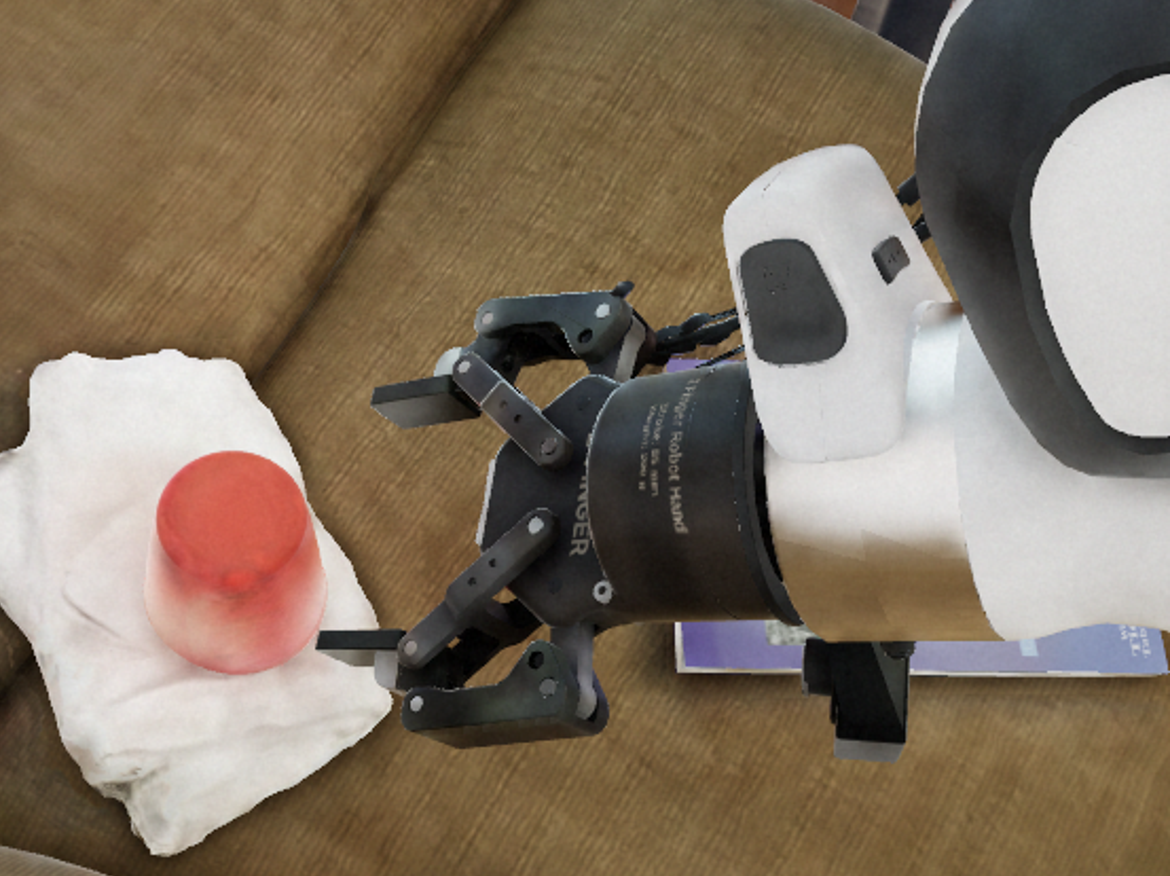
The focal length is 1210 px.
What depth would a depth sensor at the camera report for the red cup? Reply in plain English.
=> Maybe 45.5 cm.
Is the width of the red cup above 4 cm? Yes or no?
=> yes
